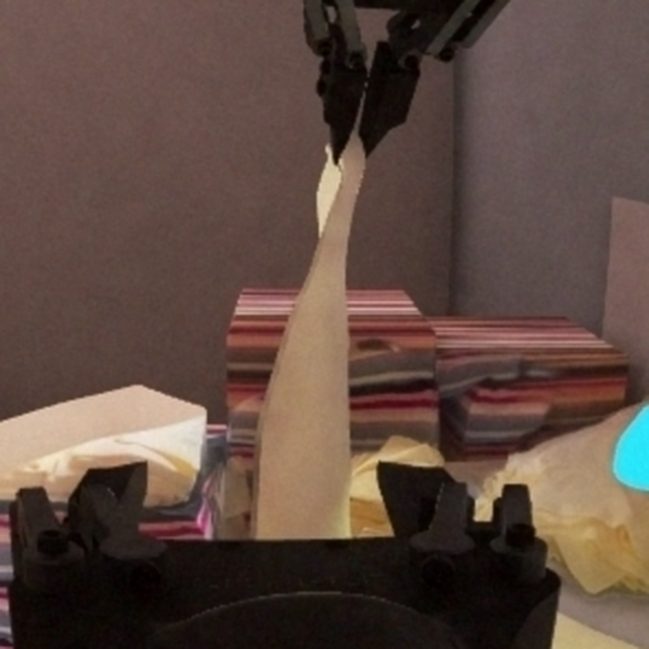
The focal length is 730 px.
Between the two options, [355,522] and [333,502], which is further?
[355,522]

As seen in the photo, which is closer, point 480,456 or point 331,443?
point 331,443

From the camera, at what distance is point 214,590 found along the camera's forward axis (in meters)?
0.113

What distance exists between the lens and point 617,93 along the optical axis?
1158 millimetres

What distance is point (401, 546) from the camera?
0.135 m

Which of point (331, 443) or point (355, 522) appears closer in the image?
point (331, 443)

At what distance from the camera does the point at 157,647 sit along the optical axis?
0.286 ft

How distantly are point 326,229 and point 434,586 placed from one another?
0.182 meters

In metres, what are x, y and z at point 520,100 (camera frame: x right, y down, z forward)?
(0.489, -0.538, 1.695)

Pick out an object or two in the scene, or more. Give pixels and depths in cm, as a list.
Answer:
- large fabric panel (284, 476): 25.1 cm

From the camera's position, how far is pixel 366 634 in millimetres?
77

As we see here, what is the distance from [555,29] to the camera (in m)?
1.416

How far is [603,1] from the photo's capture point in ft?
3.814

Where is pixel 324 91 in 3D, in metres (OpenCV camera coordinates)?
(0.001, -0.090, 0.272)

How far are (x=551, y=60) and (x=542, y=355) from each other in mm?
729

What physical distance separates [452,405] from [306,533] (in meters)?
0.814

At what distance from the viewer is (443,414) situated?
108.1 centimetres

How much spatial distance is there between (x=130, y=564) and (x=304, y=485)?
175mm
